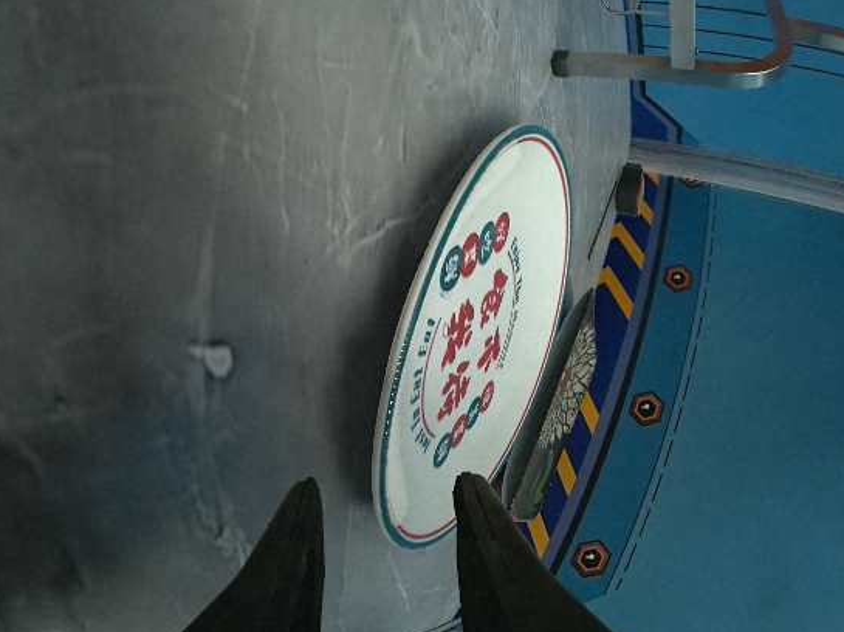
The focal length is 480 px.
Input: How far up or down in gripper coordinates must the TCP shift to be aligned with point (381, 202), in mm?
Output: 40 millimeters up
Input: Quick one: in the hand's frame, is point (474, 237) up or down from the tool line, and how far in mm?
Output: 14 millimeters up
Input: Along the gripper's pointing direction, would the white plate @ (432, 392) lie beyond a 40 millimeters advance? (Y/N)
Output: Y
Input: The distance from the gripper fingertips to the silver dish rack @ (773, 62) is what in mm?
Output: 286 millimeters
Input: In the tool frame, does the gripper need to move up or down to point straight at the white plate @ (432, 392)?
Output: down
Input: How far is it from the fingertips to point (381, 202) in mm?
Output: 89 millimeters
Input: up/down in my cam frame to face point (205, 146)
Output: up
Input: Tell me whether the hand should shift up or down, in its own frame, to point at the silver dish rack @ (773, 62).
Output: up
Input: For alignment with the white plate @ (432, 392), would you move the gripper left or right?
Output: right
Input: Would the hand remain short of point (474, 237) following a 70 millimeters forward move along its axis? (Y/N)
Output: Y
